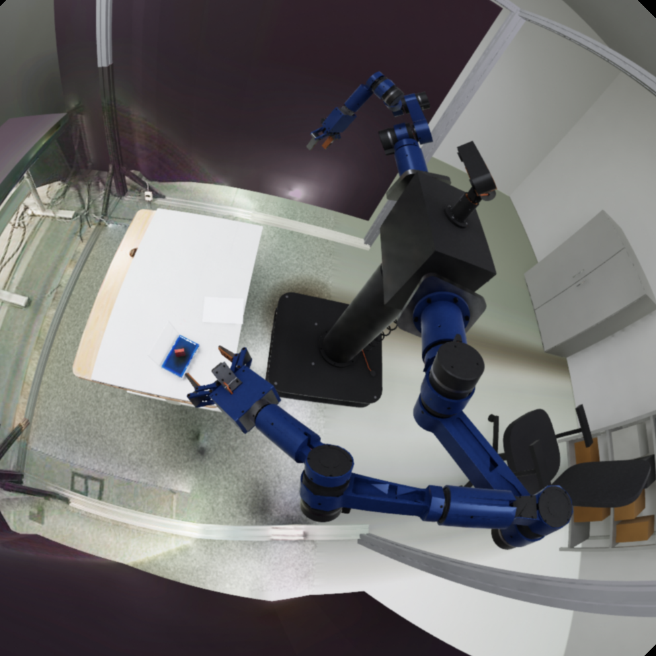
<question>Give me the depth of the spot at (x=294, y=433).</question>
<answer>15.7 inches</answer>
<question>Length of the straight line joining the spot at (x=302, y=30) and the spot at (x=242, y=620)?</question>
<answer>108.4 inches</answer>
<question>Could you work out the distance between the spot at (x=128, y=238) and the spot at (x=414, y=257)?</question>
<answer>45.3 inches</answer>
